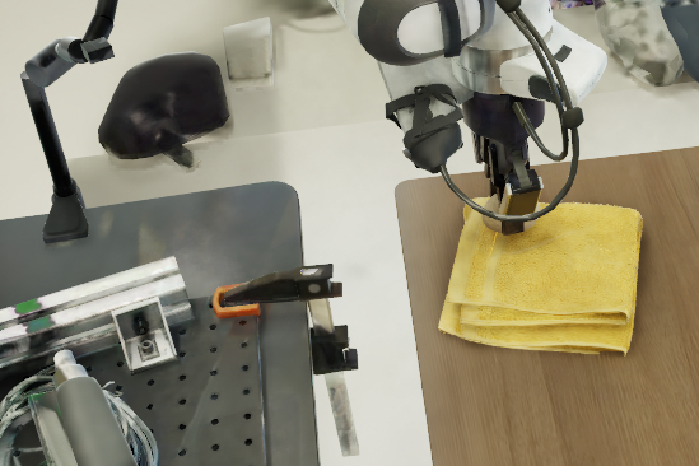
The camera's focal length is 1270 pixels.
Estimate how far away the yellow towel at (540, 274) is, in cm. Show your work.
Actual size ≈ 17.0 cm
Opposite edges: (453, 267), (636, 282)
Size in pixels = √((636 - 453)² + (282 - 267)²) = 184 px
Depth = focal length × actual size / size in pixels = 1270 × 17.0 / 184 = 117.3 cm
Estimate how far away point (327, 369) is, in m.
1.13
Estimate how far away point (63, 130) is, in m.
2.51
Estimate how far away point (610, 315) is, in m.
1.14
